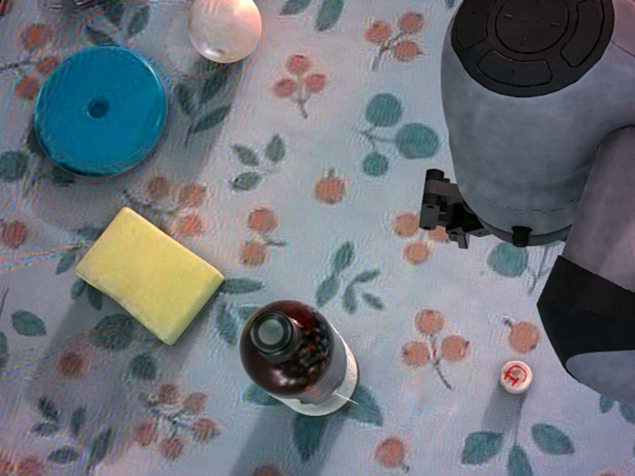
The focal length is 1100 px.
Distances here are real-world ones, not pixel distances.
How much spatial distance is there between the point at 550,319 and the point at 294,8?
52.9 cm

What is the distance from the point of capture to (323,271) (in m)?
0.89

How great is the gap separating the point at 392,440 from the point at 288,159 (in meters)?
0.25

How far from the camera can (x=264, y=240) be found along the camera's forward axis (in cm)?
90.3

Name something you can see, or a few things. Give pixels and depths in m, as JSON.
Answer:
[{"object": "white ball", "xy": [226, 23], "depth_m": 0.897}, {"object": "yellow sponge", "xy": [153, 299], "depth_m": 0.873}, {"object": "blue round disc", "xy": [90, 77], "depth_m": 0.951}]

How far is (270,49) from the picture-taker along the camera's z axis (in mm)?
948

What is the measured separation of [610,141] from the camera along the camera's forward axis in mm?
513

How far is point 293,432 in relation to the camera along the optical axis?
85.7 centimetres

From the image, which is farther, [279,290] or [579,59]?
[279,290]

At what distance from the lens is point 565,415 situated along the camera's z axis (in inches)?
32.50

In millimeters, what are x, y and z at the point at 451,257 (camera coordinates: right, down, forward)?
(106, 15, 873)

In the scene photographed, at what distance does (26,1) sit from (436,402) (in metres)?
0.52

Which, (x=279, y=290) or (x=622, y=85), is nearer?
(x=622, y=85)

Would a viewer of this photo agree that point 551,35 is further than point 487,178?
No

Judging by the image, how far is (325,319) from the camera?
72.9cm

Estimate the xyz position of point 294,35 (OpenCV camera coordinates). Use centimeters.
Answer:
(-2.0, -17.4, 94.8)

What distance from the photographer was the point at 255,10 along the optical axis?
916 millimetres

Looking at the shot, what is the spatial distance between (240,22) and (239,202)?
147 mm
